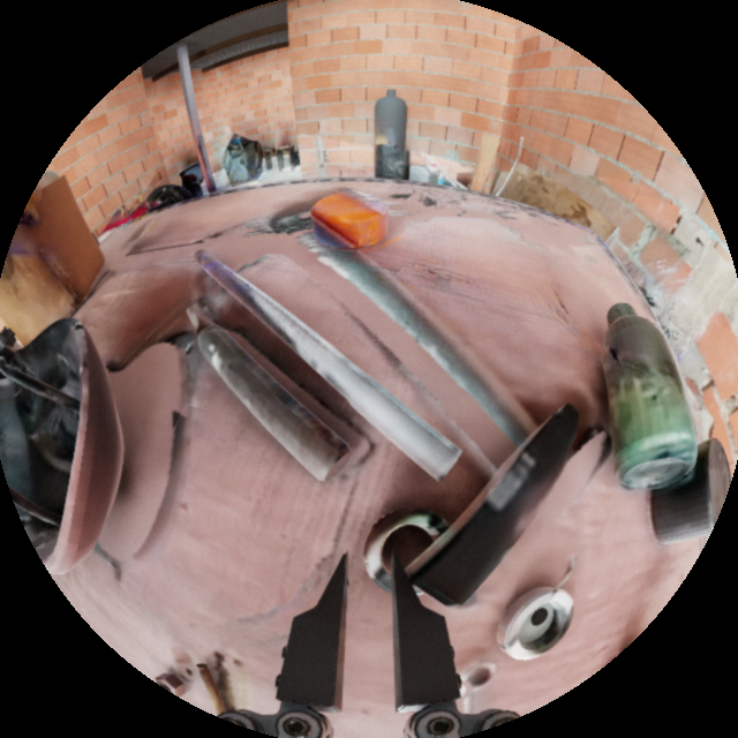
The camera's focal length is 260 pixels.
Camera-wise, the silver ring at <540, 608> or the green container at <635, 369>, which is closer? Use a full sentence. Between the silver ring at <540, 608> and the green container at <635, 369>, the one closer to the camera is the silver ring.
Of the spot at <360, 374> and the spot at <495, 490>, which is a longer way from the camera? Use a full sentence. Comparing the spot at <495, 490> and the spot at <360, 374>, the more distant object is the spot at <360, 374>.
In terms of distance to the camera, which is greater: the spot at <454, 536> or the spot at <334, 456>? Use a full sentence. Between the spot at <454, 536> and the spot at <334, 456>, the greater distance from the camera belongs to the spot at <334, 456>.
